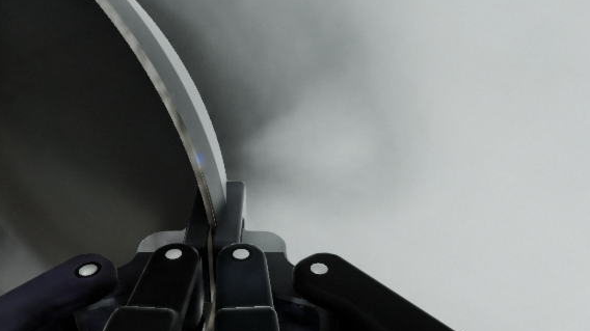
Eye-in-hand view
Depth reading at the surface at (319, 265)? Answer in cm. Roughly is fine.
9 cm
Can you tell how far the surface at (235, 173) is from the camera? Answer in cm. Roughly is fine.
16 cm
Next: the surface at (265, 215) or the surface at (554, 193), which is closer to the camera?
the surface at (554, 193)
